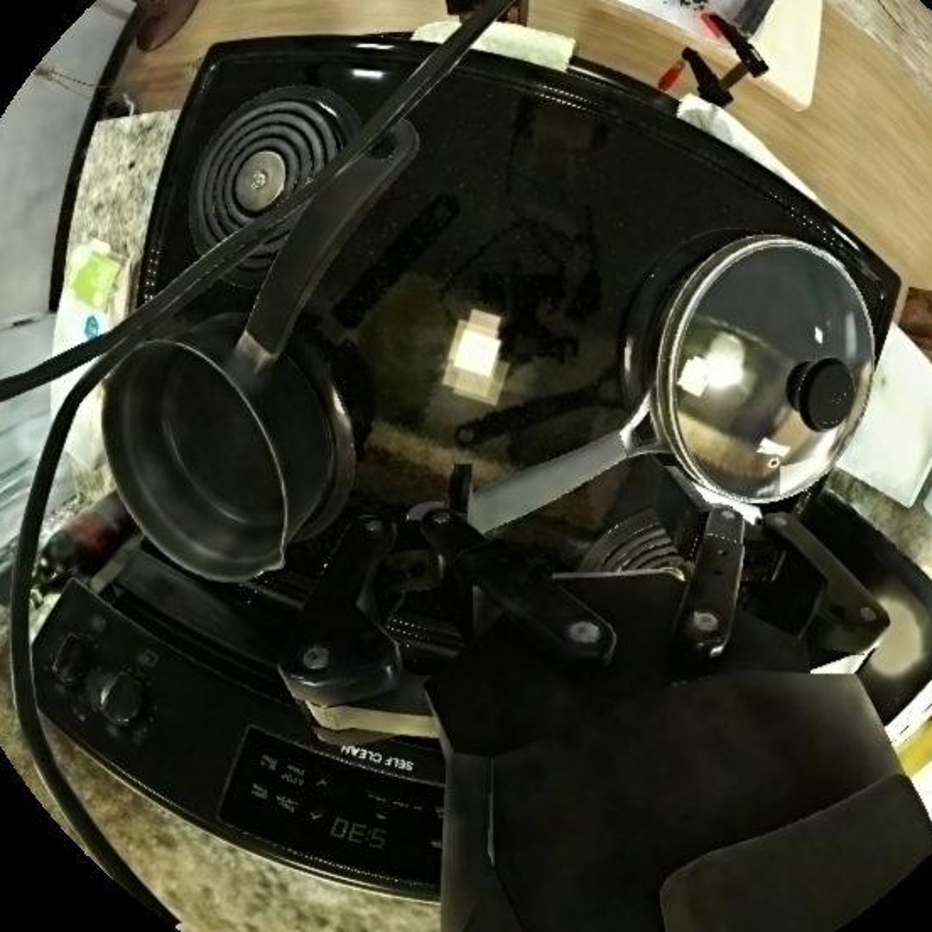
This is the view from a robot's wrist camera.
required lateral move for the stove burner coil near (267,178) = left
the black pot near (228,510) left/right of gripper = left
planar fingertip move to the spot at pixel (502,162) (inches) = 0.9 left / 7.0 up
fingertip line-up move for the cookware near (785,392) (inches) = 6.6 right / 0.8 up
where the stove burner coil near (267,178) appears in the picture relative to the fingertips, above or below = above
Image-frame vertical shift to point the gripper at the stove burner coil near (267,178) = up
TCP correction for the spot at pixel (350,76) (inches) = 6.0 left / 10.8 up
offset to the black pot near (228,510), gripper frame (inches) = 12.1 left / 4.7 down / 6.1 forward
